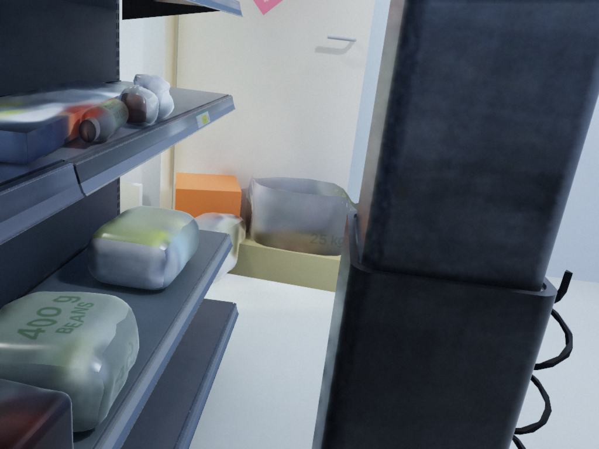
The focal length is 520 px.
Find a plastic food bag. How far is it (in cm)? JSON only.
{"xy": [117, 245], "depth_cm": 106.5}
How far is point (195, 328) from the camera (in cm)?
141.3
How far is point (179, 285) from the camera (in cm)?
115.7
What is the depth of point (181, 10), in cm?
132.1
